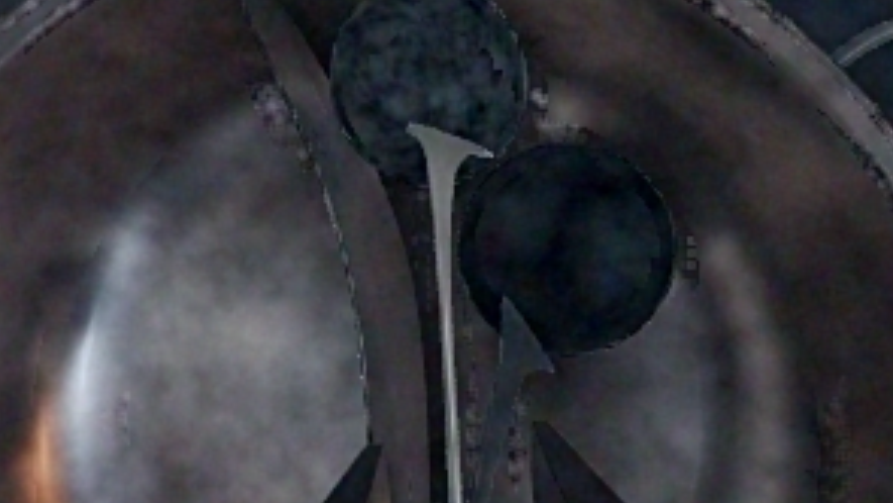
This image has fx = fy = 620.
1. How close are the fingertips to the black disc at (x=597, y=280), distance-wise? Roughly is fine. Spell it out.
eleven centimetres
